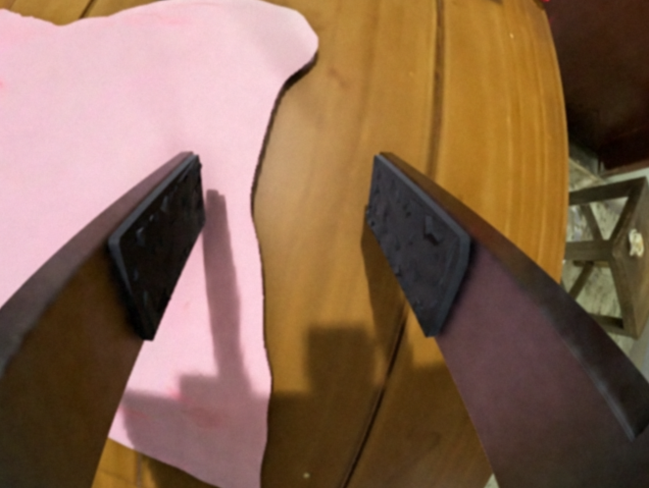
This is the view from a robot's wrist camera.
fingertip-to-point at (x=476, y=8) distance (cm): 17
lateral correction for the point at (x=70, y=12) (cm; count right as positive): -13
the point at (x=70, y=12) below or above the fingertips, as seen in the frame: above
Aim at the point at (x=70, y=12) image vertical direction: up
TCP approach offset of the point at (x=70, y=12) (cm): 8
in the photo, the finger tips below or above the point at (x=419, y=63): below
